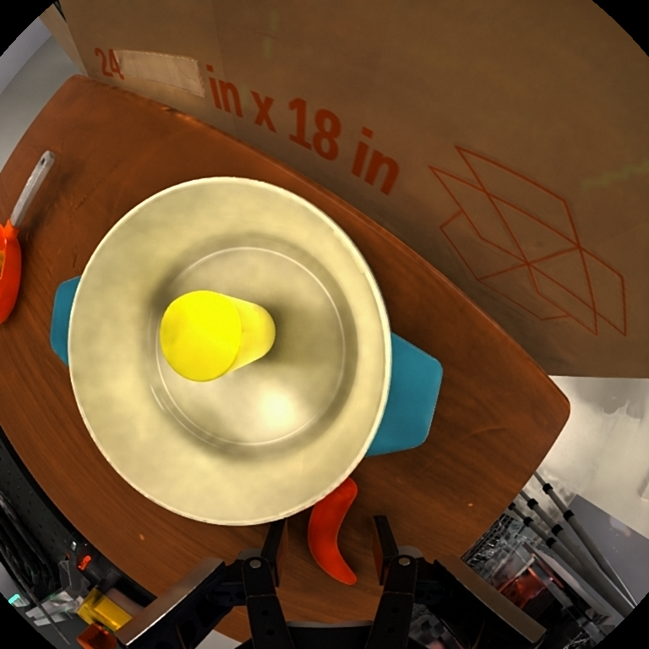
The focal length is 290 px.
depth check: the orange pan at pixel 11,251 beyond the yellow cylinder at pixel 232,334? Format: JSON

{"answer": true}

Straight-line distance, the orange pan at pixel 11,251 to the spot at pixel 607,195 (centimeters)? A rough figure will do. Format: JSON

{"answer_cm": 36}

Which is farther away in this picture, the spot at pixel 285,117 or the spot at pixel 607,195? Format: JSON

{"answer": "spot at pixel 285,117"}

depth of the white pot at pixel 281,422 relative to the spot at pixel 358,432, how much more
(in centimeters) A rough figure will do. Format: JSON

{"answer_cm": 5}

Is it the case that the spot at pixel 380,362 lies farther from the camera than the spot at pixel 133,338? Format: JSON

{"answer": false}

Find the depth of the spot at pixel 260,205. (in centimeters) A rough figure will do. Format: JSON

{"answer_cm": 10}

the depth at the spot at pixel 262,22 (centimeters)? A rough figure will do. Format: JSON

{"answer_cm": 8}

